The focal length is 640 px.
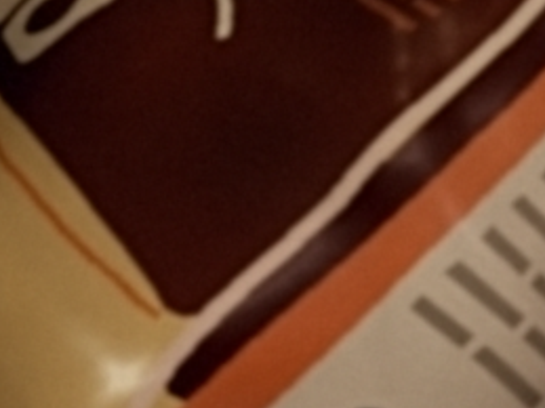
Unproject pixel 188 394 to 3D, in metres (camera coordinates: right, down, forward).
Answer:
(-0.008, 0.020, 0.068)

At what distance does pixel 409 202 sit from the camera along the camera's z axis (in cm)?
7.1

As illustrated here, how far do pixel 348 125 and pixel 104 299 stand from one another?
0.032 meters

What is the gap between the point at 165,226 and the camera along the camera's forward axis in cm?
7.3

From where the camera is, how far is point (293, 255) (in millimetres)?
71

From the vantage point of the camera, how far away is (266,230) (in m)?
0.072

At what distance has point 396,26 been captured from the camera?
0.076 m

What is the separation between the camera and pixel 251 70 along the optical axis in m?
0.075

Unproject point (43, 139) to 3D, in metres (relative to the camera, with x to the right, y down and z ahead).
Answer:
(-0.025, -0.007, 0.077)

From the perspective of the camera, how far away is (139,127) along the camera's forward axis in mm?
76

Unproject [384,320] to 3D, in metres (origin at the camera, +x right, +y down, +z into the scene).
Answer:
(0.013, 0.013, 0.072)

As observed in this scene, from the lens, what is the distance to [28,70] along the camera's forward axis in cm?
8.0

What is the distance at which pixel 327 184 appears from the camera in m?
0.072
